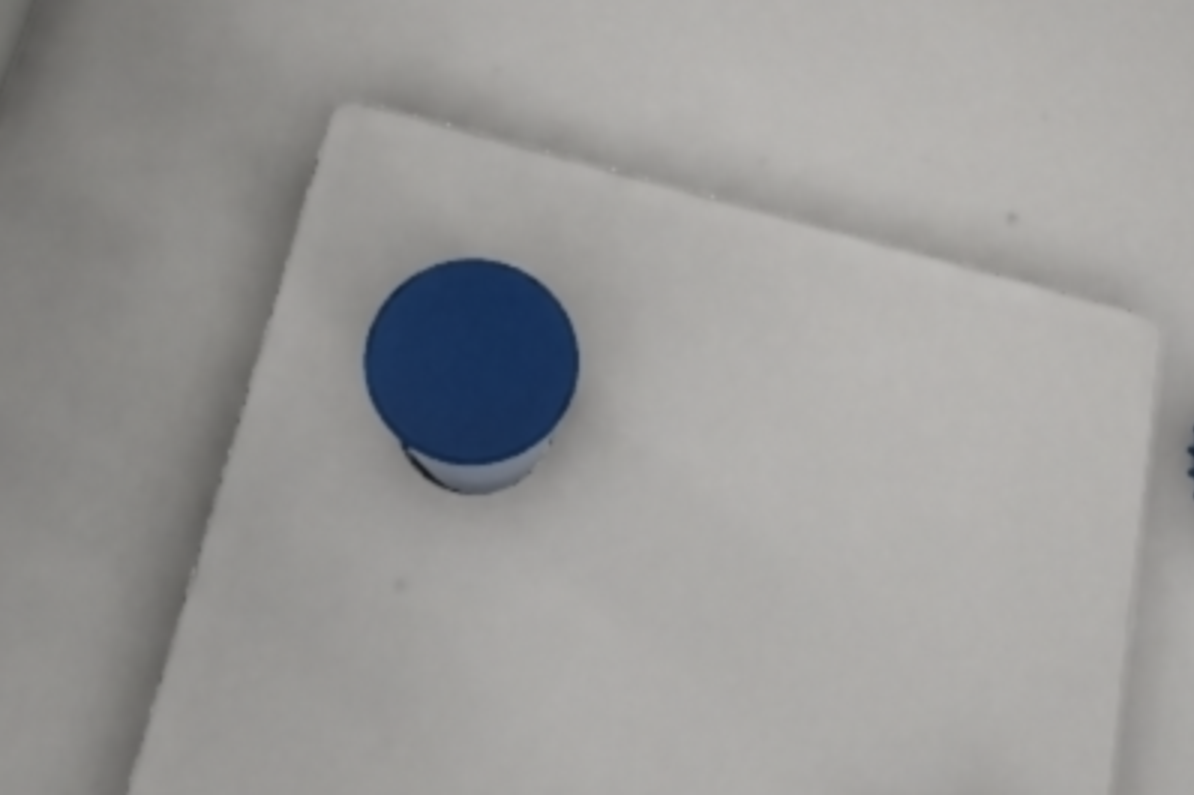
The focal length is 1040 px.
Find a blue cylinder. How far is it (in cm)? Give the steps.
Pixel: (493, 400)
Endpoints: (396, 288), (548, 440)
Apparent size = sqrt((548 - 396)^2 + (440 - 288)^2) = 215 px
Real size: about 1.6 cm
Depth = focal length * real size / apparent size = 1040 * 1.6 / 215 = 7.7 cm
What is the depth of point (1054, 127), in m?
0.152
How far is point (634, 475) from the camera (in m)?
0.116
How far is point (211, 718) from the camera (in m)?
0.103
